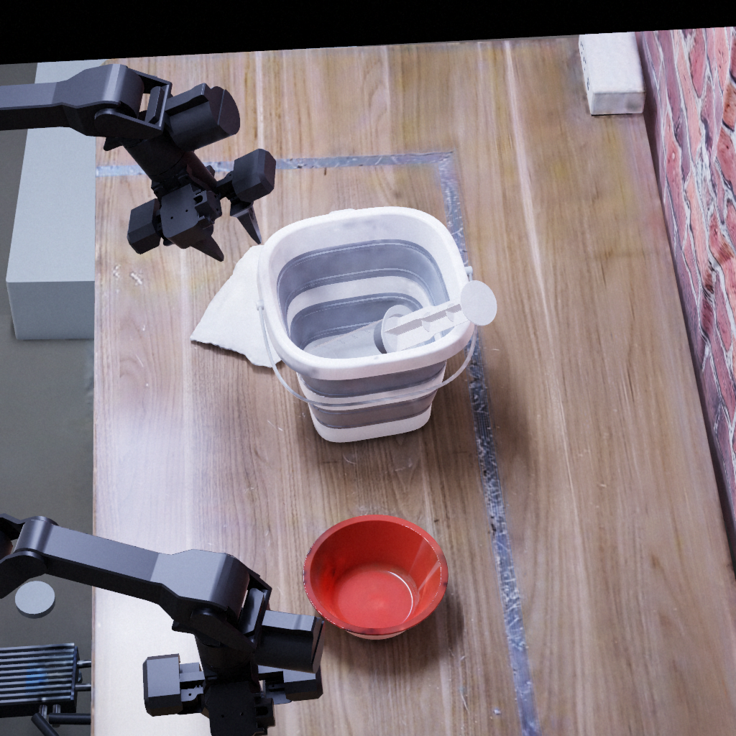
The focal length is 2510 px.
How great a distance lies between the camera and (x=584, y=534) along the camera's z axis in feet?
9.600

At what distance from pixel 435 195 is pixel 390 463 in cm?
44.3

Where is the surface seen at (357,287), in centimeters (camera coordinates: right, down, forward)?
(-1.3, -9.8, 303.9)

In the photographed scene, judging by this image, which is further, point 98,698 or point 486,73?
point 486,73

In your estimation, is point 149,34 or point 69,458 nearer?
point 149,34

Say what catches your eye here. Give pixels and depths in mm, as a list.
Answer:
- red bowl (361, 576): 2885 mm
- white power outlet box (613, 87): 3329 mm

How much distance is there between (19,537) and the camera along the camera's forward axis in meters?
2.501

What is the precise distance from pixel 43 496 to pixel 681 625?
1.487m

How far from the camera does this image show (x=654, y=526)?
2.933 metres

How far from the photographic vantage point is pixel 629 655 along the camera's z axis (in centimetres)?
282.0

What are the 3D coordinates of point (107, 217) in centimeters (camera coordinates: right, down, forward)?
(-33.8, -19.5, 324.8)

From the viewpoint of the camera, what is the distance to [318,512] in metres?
2.948

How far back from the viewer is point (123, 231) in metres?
3.232

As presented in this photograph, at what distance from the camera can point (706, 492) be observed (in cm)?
296.3

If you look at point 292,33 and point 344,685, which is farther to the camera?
point 344,685

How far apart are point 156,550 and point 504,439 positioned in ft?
1.445

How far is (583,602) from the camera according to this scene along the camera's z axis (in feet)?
9.401

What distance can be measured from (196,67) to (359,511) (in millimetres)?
781
